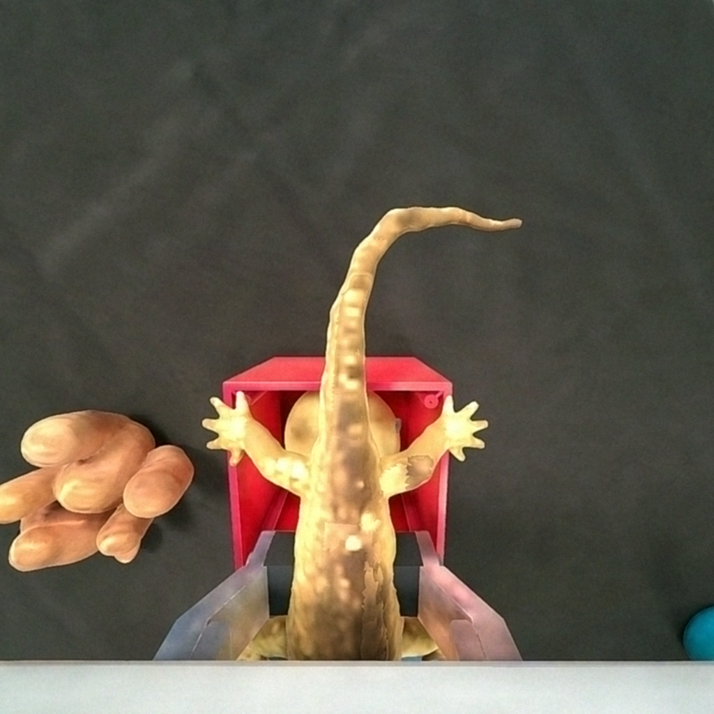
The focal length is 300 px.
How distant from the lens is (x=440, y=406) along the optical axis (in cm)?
13.6

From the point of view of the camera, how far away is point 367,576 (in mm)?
83

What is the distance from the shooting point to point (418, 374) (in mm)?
147

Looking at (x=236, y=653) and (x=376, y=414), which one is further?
(x=376, y=414)

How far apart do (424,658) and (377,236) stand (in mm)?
162

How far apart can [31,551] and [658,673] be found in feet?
0.902

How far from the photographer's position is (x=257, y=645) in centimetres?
10.4

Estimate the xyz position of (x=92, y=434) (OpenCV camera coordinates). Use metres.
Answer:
(-0.153, 0.045, 0.172)

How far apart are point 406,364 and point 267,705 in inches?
5.74

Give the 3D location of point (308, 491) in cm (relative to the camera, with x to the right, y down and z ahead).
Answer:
(-1.5, 4.1, 9.0)

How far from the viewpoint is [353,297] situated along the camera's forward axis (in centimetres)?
8.9

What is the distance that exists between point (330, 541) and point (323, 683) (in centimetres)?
3.1

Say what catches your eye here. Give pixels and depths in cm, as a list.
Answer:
- lumpy orange-brown toy (110,480): 18.1 cm
- yellow toy lizard (328,535): 8.5 cm

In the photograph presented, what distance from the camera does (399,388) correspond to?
0.131 m

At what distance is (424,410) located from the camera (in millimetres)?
166

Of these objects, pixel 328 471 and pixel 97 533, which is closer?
pixel 328 471

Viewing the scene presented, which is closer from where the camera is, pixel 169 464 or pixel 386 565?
pixel 386 565

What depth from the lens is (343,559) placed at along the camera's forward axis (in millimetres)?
82
